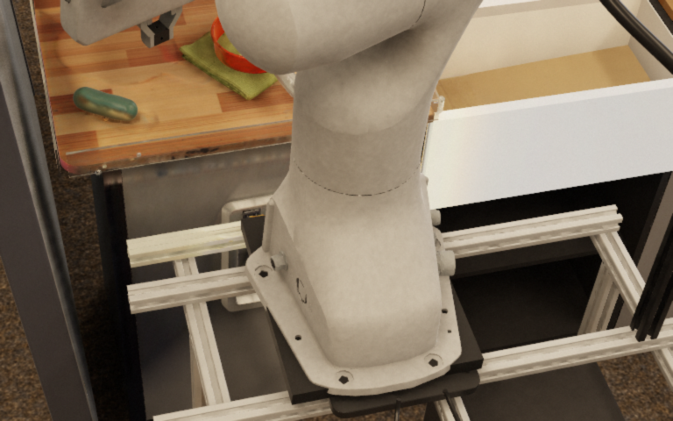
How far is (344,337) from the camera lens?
103.3cm

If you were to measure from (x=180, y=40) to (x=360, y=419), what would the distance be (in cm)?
59.6

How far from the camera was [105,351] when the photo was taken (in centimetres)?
173.3

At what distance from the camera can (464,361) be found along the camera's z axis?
1.07 metres

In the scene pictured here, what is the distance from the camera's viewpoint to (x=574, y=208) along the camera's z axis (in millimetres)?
1698

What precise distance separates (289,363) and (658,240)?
29.26 inches

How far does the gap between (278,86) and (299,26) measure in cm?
51.1

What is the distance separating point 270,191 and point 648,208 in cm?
51.7

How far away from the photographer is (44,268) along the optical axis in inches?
45.48

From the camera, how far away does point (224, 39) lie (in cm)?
136.3

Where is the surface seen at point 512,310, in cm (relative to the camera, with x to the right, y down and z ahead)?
(25.2, 14.3, 178.8)

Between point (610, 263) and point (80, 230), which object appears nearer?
point (610, 263)

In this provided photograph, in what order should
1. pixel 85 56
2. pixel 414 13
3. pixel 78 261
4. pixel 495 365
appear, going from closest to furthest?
1. pixel 414 13
2. pixel 495 365
3. pixel 85 56
4. pixel 78 261

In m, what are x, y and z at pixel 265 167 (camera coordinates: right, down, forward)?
(-0.076, -0.046, 1.338)

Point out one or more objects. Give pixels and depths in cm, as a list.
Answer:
- green cloth (199,58): 134.3 cm

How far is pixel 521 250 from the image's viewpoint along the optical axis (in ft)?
5.38

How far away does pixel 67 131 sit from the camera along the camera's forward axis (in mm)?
1272

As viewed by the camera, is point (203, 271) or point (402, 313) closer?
point (402, 313)
